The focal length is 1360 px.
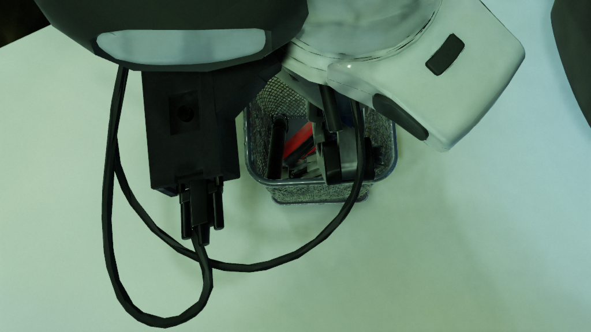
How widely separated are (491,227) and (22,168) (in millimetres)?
340

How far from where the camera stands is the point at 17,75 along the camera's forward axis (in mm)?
1006

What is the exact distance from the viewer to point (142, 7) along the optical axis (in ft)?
1.694

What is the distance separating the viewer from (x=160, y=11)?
51.7cm

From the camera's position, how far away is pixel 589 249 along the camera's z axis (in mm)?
961

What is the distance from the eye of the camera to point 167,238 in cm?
67.6

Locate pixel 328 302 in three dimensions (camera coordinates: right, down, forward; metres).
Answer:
(0.023, 0.096, 0.953)

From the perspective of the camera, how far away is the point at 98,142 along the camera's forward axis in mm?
990

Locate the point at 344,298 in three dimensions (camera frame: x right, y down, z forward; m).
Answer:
(0.034, 0.093, 0.954)

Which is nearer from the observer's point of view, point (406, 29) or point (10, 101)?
point (406, 29)

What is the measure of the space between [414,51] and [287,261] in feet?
0.405

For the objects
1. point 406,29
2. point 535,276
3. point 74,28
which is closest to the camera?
point 74,28

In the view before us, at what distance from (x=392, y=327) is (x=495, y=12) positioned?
0.251 meters

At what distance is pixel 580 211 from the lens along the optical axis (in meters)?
0.969

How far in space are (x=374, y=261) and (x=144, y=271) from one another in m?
0.163

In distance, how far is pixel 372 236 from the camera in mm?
967

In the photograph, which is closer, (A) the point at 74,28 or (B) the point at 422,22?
(A) the point at 74,28
